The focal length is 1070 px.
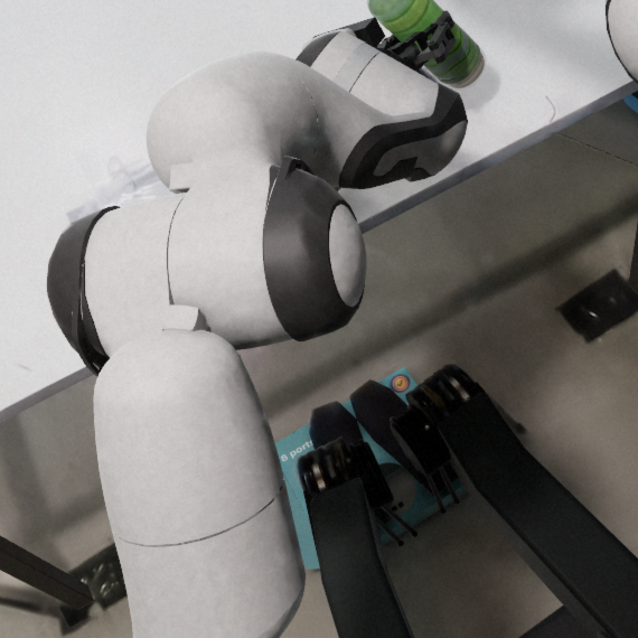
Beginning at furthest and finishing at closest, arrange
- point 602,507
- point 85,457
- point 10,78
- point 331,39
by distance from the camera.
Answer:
point 85,457
point 602,507
point 10,78
point 331,39

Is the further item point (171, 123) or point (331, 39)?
point (331, 39)

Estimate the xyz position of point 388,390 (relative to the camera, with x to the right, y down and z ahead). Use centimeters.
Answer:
(12.9, 12.7, 198.3)

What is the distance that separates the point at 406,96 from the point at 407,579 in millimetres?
1117

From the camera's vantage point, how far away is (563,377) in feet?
6.61

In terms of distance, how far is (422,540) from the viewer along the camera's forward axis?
1926mm

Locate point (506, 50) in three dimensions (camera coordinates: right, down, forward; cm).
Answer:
(25.9, -37.0, 143.2)

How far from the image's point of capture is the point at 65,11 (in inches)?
62.97

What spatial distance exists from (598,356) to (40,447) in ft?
3.55

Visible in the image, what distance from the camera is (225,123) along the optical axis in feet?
2.34

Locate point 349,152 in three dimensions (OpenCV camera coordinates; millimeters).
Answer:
(25, -134, 852)

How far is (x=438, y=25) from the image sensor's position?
4.038 feet

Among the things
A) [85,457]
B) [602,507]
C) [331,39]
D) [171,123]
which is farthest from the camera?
[85,457]

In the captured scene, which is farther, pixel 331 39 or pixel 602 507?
pixel 602 507

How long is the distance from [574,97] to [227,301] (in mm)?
857

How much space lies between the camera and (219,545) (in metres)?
0.65

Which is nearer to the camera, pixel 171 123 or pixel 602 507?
pixel 171 123

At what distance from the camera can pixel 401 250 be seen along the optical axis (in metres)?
2.19

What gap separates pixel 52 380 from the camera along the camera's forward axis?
4.317ft

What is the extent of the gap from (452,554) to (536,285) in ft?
1.80

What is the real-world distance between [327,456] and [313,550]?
50.4 cm

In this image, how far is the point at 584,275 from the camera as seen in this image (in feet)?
6.89

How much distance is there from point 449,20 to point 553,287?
95.5 centimetres
